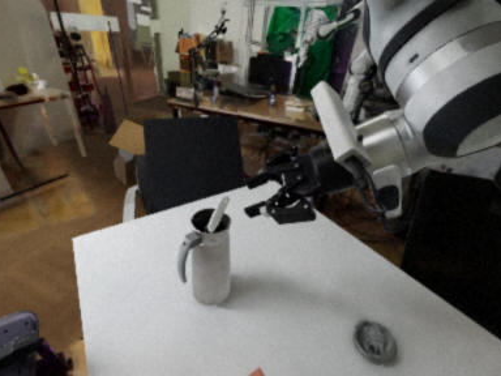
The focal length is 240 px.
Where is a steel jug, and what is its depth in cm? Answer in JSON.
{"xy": [212, 281], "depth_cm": 54.3}
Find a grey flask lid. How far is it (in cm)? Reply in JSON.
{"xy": [364, 334], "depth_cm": 54.0}
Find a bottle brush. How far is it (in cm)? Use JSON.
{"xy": [214, 217], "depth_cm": 43.8}
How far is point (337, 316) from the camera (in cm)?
58.7
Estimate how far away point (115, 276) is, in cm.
64.7
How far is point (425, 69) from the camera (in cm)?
21.0
